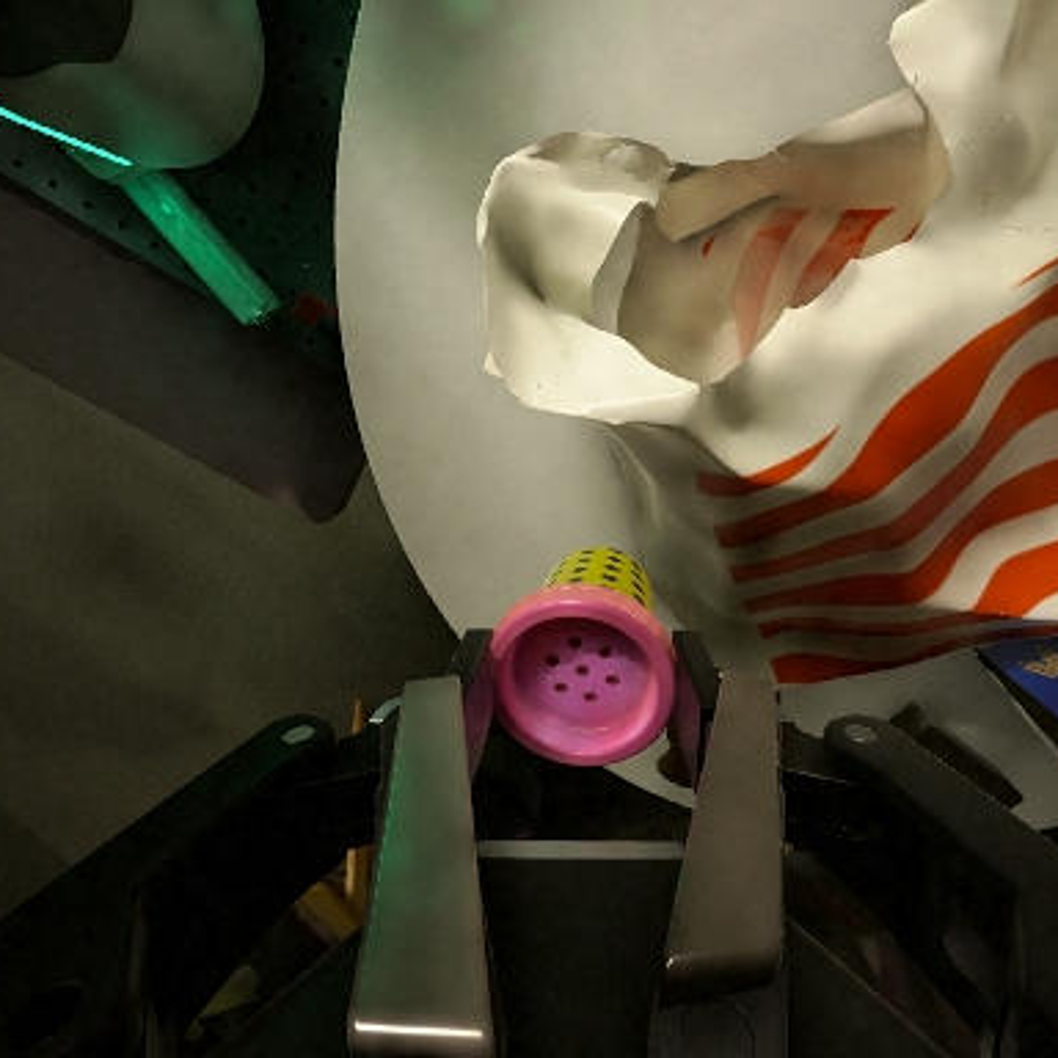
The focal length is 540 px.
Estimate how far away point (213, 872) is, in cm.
7.5
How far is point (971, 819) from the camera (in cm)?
7.5
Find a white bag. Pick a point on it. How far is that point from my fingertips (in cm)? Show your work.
Where the fingertips would meet: at (581, 660), depth ≈ 14.9 cm
White bag: at (924, 312), depth ≈ 24.2 cm
Ahead = object depth − fingertip depth = 24.2 − 14.9 = 9.3 cm
Right of the fingertips ≈ 15.5 cm
Down from the fingertips ≈ -13.4 cm
Straight-line distance = √(ahead² + right² + down²) = √(9.3² + 15.5² + (-13.4)²) = 22.5 cm
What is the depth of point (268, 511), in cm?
156.4
